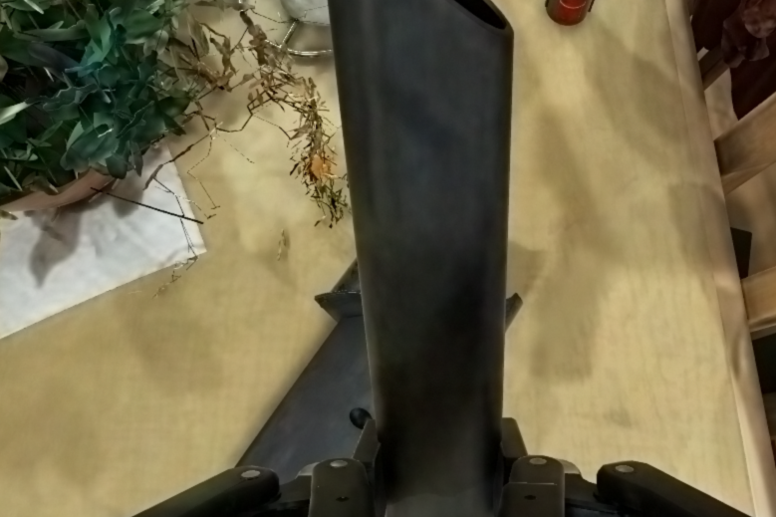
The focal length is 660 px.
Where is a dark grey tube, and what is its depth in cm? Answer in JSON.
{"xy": [448, 192], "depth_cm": 12.6}
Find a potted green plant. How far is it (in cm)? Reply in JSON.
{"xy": [46, 75], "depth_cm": 28.9}
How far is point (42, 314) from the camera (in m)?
0.441
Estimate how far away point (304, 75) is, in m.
0.513
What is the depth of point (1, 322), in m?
0.439
